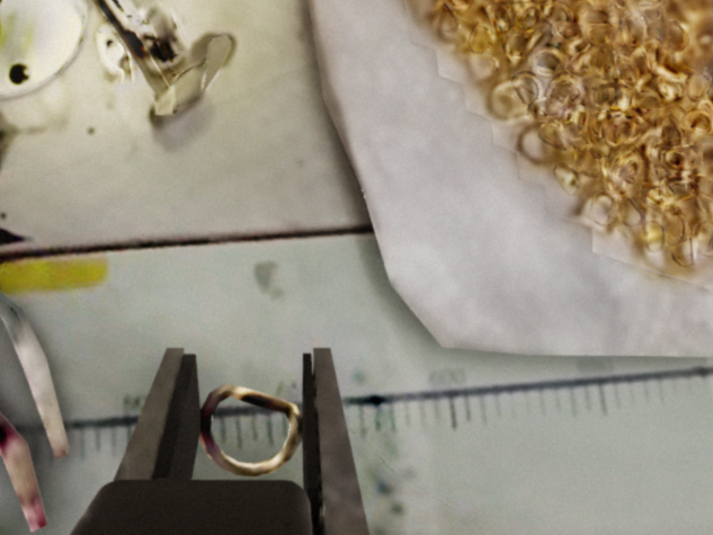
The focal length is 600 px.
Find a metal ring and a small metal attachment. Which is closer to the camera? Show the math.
Metal ring: at (231, 390), depth: about 14.9 cm
Small metal attachment: at (118, 46), depth: about 20.7 cm
Compare the depths: 14.9 < 20.7
Closer: metal ring
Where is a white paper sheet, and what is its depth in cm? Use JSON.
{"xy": [533, 293], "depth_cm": 19.0}
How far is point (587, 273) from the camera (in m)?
0.198
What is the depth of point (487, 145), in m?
0.202
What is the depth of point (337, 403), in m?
0.126
